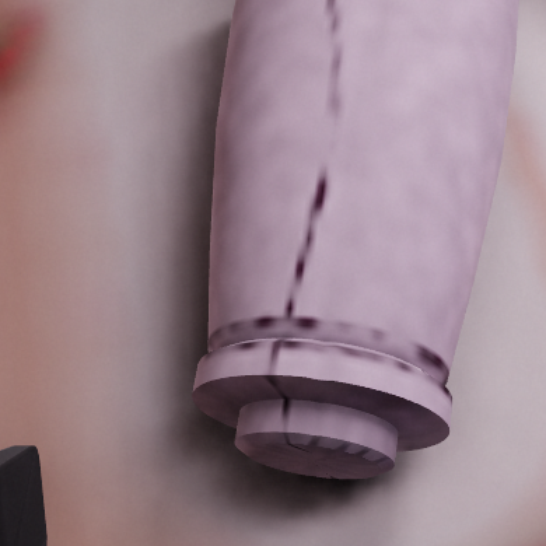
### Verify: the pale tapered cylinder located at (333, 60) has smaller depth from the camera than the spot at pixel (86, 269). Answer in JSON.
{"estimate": true}

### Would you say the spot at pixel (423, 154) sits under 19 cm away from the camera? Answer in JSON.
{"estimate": true}

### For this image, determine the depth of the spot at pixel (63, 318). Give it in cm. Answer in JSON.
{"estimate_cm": 18.0}

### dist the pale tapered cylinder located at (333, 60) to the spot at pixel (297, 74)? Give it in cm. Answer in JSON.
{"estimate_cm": 0.6}

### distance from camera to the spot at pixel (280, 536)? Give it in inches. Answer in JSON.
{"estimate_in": 6.3}

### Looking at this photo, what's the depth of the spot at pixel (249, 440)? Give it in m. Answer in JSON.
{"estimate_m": 0.144}

